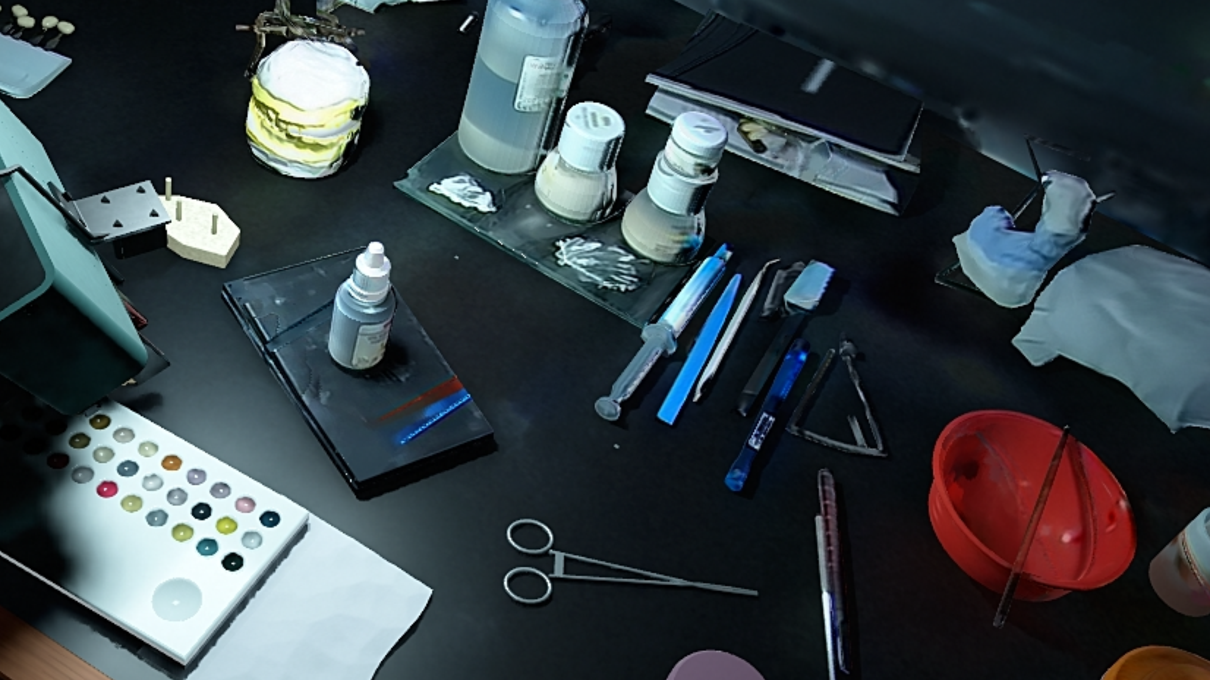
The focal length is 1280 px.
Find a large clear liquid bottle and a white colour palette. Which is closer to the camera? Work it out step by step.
Large clear liquid bottle: pixel (528, 22), depth: about 73.5 cm
White colour palette: pixel (163, 581), depth: about 56.7 cm
Compare the depths: 56.7 < 73.5
Closer: white colour palette
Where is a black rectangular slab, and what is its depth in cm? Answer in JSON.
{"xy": [361, 412], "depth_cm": 65.4}
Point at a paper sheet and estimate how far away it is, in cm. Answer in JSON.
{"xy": [306, 658], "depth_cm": 56.7}
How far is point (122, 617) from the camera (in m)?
0.551
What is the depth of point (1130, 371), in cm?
79.3
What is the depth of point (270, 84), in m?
0.747
